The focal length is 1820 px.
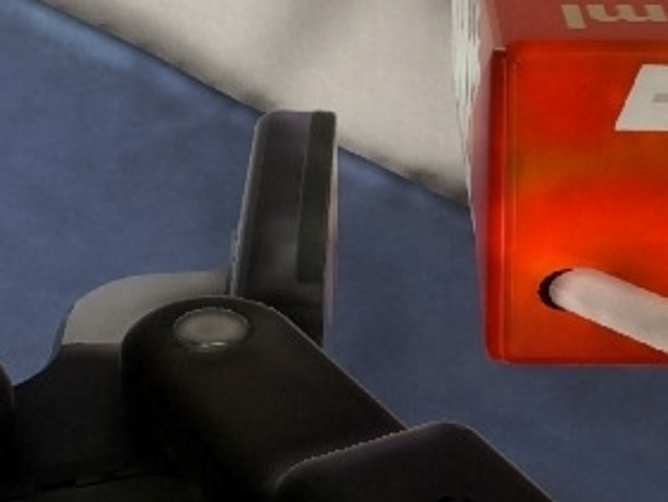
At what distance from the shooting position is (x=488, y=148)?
0.520 feet

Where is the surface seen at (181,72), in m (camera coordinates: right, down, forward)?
(-0.020, -0.024, 0.244)

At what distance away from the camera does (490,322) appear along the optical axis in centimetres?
16.6

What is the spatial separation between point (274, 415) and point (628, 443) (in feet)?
0.545

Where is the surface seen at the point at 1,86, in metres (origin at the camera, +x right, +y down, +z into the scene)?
(-0.044, -0.022, 0.243)

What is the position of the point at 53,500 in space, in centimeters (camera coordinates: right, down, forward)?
(-1.7, 1.6, 11.4)

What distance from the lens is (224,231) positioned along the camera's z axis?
0.841 feet

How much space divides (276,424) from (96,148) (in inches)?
5.67

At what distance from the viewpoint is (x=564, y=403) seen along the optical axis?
265 mm

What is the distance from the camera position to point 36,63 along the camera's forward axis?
0.790 feet

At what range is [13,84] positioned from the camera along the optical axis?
24.3 centimetres

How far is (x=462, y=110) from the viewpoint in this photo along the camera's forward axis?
0.203 meters

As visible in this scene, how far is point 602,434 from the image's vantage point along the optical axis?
26.7 cm

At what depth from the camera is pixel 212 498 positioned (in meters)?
0.108
